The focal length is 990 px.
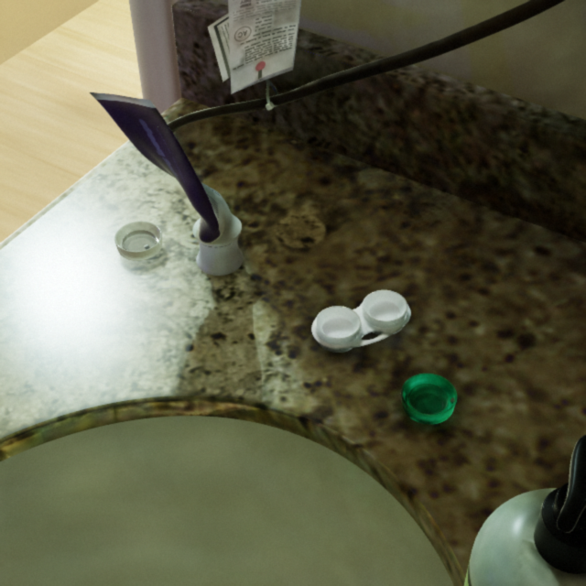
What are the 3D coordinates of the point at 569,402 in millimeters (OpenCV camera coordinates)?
(158, 63, 567)

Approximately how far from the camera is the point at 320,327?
59.7 centimetres

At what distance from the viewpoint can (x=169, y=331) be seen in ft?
2.003

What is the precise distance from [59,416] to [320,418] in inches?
5.89

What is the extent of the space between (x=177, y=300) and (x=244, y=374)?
77 mm

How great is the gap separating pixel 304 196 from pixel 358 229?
0.052 metres

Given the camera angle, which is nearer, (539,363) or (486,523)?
(486,523)

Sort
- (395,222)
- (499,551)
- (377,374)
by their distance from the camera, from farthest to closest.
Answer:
(395,222)
(377,374)
(499,551)

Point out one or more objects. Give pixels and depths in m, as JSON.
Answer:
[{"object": "black power cord", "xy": [510, 15], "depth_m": 0.508}]

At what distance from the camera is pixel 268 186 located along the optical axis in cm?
71.1

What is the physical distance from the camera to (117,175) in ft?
2.371

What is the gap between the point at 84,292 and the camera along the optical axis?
0.636m

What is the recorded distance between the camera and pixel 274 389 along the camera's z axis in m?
0.576

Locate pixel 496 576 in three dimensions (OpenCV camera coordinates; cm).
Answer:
(7.4, 10.2, 35.7)

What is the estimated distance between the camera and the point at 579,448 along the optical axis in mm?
319

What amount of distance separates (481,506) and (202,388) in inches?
6.78

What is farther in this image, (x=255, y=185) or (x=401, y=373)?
(x=255, y=185)

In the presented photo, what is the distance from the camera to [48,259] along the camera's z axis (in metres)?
0.659
